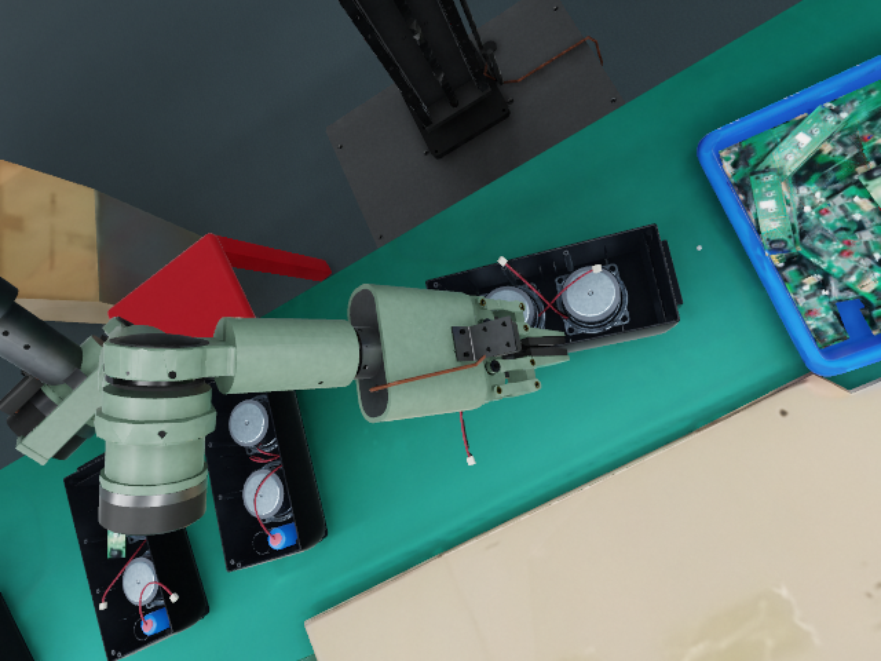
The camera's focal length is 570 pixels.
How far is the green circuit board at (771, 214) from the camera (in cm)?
55.0
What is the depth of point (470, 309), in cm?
45.6
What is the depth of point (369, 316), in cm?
41.0
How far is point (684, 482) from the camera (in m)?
0.534
